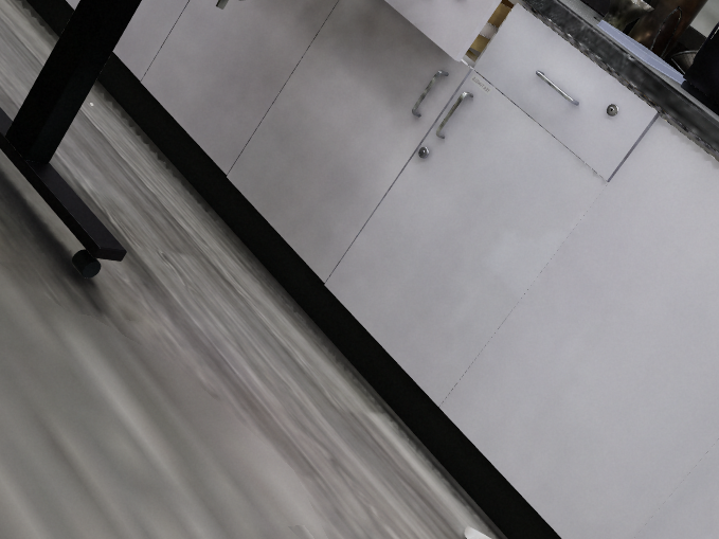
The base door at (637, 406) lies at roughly 225 cm from the camera.
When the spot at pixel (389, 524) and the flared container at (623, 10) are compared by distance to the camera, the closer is the spot at pixel (389, 524).
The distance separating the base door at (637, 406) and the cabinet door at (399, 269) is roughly 60 cm.
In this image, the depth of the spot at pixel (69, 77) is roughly 232 cm.
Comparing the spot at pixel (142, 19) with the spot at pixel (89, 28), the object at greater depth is the spot at pixel (142, 19).
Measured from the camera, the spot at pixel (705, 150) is 225 cm away.
